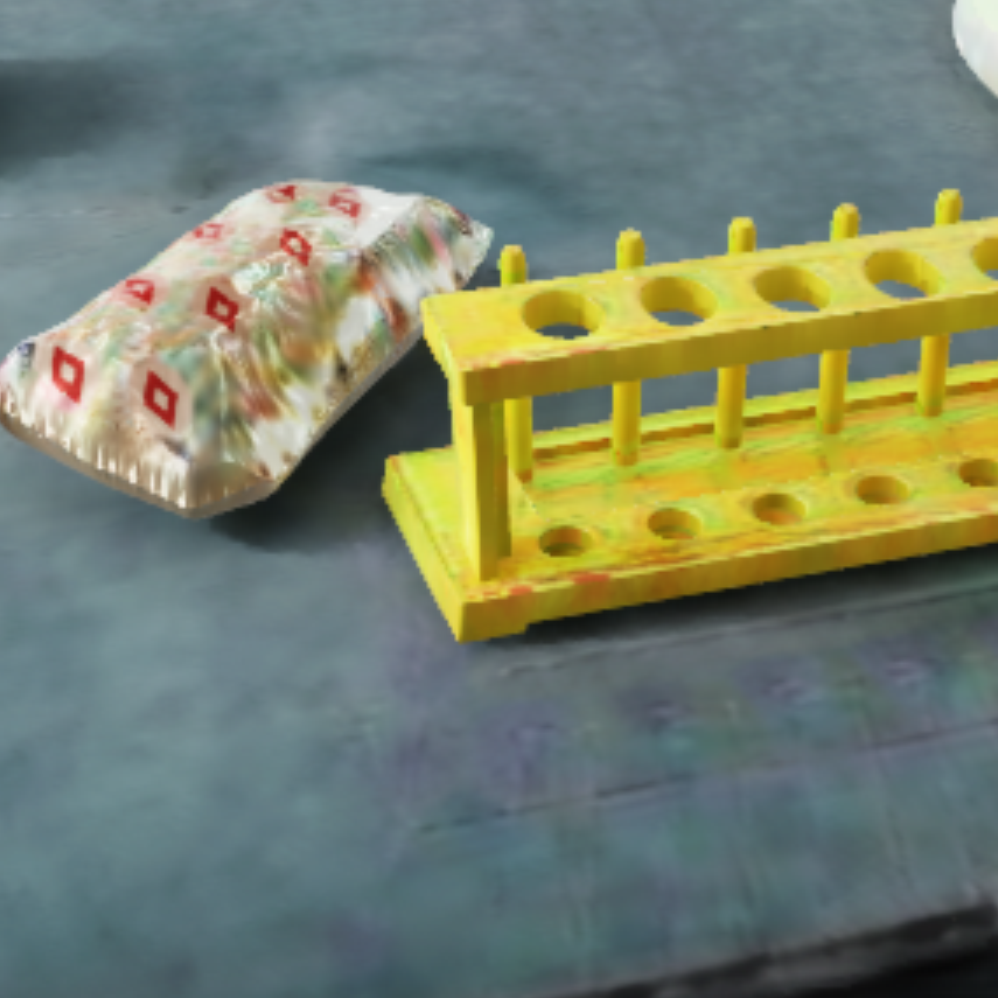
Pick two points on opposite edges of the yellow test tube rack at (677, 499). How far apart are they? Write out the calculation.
True span: about 9.2 cm
Edges: (783, 248), (839, 567)
Apparent span = sqrt((839 - 783)^2 + (567 - 248)^2) = 324 px
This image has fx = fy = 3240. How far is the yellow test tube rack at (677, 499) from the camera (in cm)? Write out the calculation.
Depth = focal length * true span / apparent span = 3240 * 9.2 / 324 = 92.0 cm
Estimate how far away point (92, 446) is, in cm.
91.0
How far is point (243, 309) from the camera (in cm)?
92.8
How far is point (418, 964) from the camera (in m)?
0.783
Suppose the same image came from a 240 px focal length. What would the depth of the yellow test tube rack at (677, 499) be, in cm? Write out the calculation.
Depth = focal length * true span / apparent span = 240 * 9.2 / 324 = 6.8 cm
